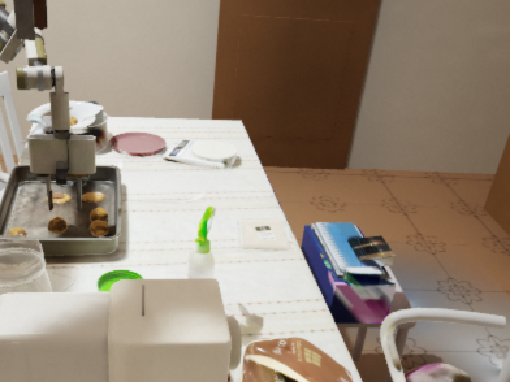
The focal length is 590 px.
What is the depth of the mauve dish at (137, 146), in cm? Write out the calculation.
Actual size ≈ 18.3 cm
Opposite edges: (109, 141), (165, 147)
Apparent size = sqrt((165 - 109)^2 + (147 - 141)^2) = 56 px
Depth = focal length * actual size / apparent size = 590 * 18.3 / 56 = 192.8 cm
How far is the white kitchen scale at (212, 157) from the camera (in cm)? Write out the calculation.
Actual size ≈ 22.7 cm
Opposite edges: (163, 154), (235, 154)
Apparent size = 235 - 163 = 72 px
Depth = focal length * actual size / apparent size = 590 * 22.7 / 72 = 186.0 cm
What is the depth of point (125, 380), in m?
0.70
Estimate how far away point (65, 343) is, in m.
0.69
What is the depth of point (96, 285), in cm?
124.5
